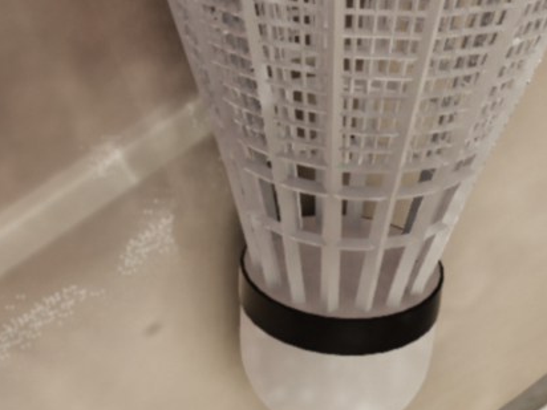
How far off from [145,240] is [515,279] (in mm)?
62

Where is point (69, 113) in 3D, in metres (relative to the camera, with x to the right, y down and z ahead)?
(-0.026, -0.012, 0.145)

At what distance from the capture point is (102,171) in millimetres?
148

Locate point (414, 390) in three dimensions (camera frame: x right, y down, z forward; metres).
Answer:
(0.018, 0.024, 0.149)

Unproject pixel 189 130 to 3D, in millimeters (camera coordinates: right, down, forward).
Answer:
(-11, -10, 151)

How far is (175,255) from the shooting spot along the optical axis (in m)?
0.156

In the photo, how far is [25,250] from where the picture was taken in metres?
0.147

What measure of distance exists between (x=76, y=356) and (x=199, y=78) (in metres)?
0.046

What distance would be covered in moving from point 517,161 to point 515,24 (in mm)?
64

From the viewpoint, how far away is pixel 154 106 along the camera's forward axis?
14.9cm

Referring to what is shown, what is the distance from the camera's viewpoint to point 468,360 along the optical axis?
0.180m

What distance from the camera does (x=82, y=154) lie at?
147 mm

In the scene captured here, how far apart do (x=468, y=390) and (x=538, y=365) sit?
1.3cm

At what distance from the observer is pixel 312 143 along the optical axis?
0.395ft

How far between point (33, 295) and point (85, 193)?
0.60 inches

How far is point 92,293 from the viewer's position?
153 mm

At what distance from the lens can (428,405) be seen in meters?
0.180
